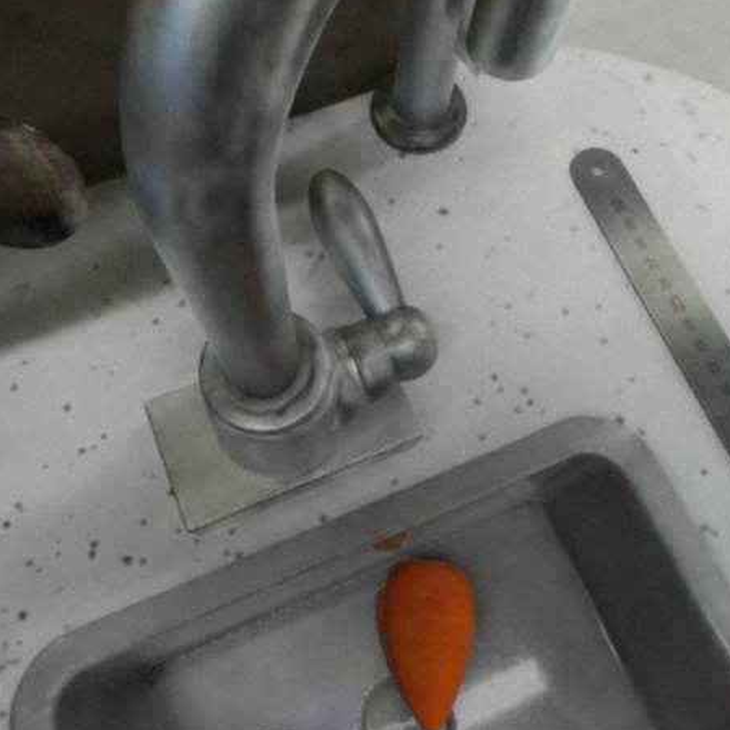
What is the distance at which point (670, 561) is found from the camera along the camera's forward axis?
20.9cm

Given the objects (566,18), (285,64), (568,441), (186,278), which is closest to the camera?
(285,64)

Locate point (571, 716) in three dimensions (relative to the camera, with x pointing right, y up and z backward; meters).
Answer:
(0.093, -0.159, -0.247)

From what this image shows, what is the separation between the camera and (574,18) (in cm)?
106.3

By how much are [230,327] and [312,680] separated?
211 millimetres

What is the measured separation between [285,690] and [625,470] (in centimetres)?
17.5

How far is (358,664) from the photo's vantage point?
248mm

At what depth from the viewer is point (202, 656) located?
0.244m

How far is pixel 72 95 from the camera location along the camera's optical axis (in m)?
0.205

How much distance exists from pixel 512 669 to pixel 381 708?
6.3 centimetres

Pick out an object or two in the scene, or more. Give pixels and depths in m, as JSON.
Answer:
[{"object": "orange toy food", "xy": [417, 633], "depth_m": 0.240}, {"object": "tap lever", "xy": [394, 329], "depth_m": 0.174}]

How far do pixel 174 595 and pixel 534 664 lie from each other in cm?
16.8

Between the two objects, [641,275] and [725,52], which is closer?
[641,275]

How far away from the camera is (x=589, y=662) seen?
255mm

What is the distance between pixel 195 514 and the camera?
0.612ft

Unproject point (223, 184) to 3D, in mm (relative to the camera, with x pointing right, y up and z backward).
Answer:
(-16, 21, -65)

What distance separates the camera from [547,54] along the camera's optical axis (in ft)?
0.385

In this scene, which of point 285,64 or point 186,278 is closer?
point 285,64
